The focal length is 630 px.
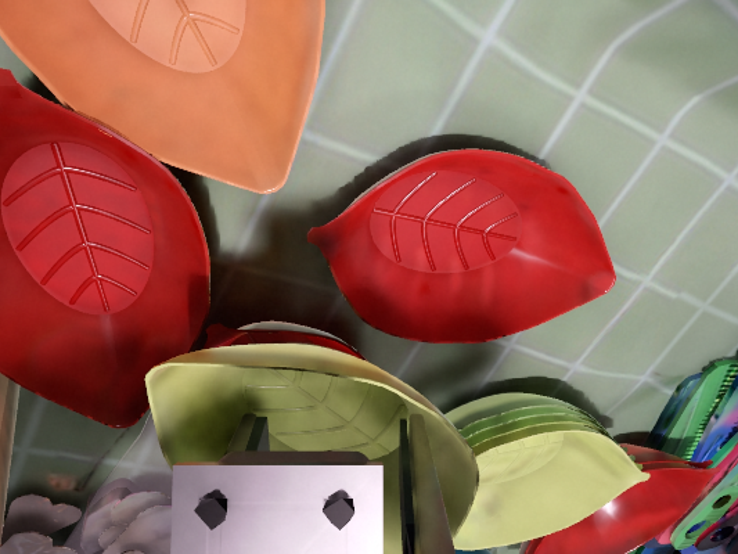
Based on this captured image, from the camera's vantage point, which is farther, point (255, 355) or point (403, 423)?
point (403, 423)

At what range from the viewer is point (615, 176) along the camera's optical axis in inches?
9.20

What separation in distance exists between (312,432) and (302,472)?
114mm

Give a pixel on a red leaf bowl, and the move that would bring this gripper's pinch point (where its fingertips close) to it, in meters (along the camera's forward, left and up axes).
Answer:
(427, 269), offset (0.050, -0.031, 0.052)

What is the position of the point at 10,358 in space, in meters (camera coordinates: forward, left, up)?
(0.189, 0.106, -0.024)

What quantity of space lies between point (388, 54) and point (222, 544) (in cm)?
14.9

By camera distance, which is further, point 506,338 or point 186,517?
point 506,338

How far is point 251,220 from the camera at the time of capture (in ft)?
0.678

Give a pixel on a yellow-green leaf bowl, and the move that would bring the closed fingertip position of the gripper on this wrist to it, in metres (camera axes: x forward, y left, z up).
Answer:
(554, 493), offset (0.109, -0.096, -0.051)

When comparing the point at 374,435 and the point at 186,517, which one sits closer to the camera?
the point at 186,517

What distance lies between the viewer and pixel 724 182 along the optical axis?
249 mm

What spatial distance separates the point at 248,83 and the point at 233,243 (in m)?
0.056

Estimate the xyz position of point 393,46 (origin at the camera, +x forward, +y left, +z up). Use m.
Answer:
(0.187, -0.007, 0.068)

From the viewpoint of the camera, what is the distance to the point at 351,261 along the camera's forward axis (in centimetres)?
20.5

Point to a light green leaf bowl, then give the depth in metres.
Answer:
[479, 407], 0.264 metres

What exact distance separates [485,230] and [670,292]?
106 mm

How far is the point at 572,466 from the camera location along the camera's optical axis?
0.289 meters

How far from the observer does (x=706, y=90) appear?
216mm

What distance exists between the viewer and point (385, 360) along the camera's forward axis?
0.256 meters

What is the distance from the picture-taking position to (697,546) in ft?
1.186
